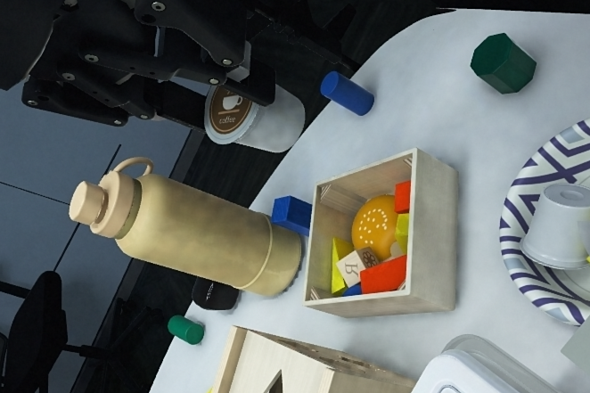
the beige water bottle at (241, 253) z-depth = 63.1 cm
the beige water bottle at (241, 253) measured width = 9.0 cm
